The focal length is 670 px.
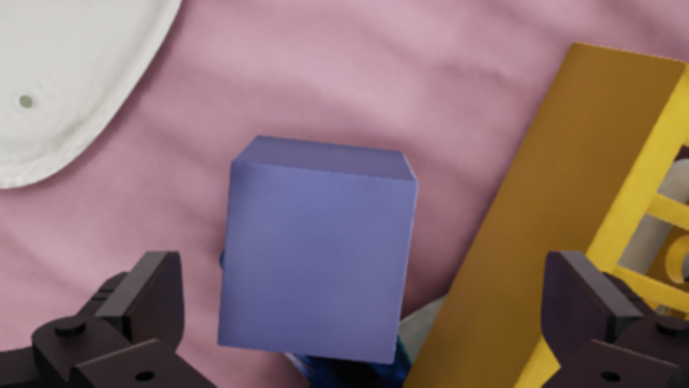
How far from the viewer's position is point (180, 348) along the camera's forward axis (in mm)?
341

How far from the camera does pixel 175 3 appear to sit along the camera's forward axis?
0.856 feet

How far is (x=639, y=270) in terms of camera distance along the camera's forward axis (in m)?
0.314

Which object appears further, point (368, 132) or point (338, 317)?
point (368, 132)

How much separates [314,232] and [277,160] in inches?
1.15

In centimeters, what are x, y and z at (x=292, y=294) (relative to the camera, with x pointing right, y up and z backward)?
(-1.9, -3.7, -24.5)

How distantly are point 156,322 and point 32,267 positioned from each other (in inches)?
8.74

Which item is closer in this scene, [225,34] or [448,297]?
[225,34]

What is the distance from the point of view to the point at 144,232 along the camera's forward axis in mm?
319

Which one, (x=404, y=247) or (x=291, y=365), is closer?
(x=404, y=247)

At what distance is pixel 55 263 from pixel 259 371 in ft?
0.375

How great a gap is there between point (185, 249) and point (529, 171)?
6.46 inches

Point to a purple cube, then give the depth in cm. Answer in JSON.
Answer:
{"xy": [353, 239], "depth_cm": 24.0}

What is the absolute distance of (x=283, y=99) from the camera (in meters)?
0.295

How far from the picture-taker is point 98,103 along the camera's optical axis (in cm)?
28.8

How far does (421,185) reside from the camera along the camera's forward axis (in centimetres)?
30.8

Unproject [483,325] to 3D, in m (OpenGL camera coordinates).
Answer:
(0.057, -0.053, -0.271)

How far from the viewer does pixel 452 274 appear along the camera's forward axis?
1.060ft
